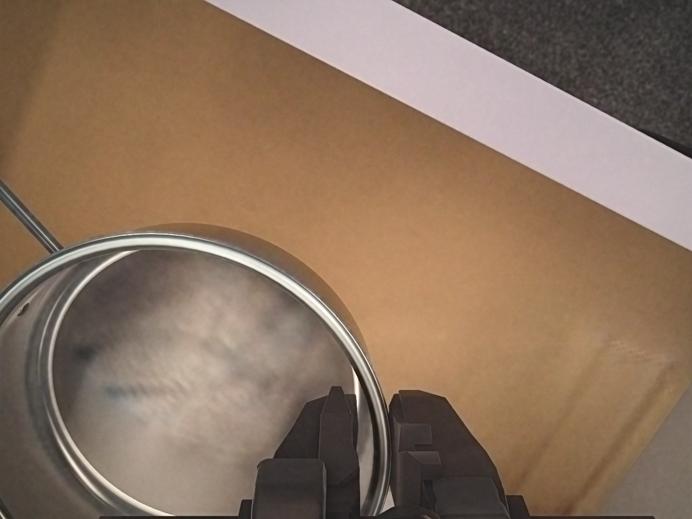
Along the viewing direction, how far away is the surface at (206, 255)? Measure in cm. 15.6
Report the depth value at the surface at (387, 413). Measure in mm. 163
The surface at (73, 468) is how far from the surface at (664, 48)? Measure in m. 0.620
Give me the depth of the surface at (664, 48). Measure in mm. 664
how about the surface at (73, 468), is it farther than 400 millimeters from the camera no
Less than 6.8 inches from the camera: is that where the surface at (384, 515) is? yes
